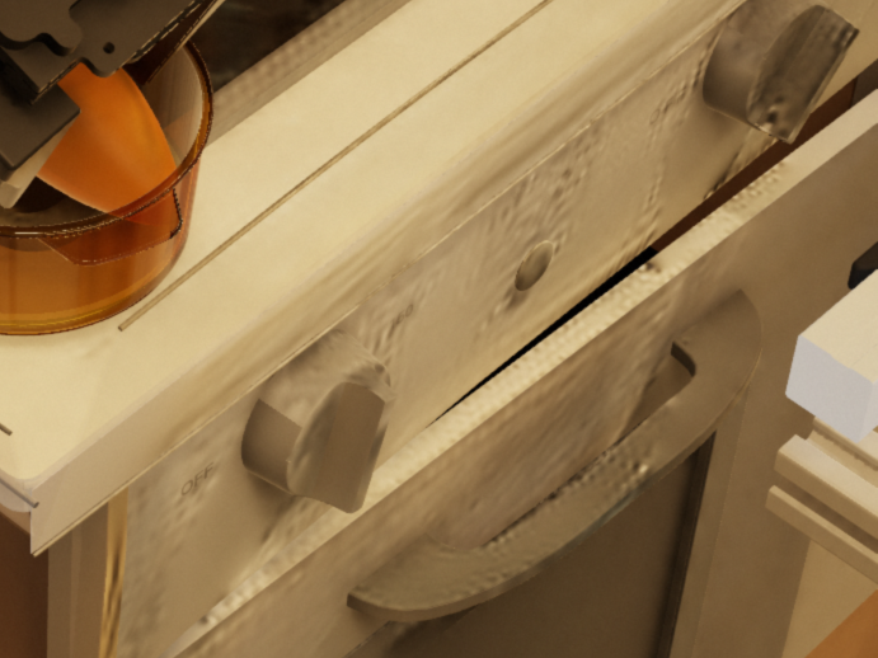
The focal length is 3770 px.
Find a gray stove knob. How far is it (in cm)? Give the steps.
Position in the image: (318, 437)
Edges: (294, 495), (347, 331)
Size in pixels = √((347 − 294)² + (495 − 331)²) = 172 px
True size ≈ 4.1 cm
Distance = focal length × true size ÷ size in pixels = 3770 × 4.1 ÷ 172 = 89.9 cm
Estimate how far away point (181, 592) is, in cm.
92.3
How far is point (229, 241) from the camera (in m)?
0.82
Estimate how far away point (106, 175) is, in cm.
84.8
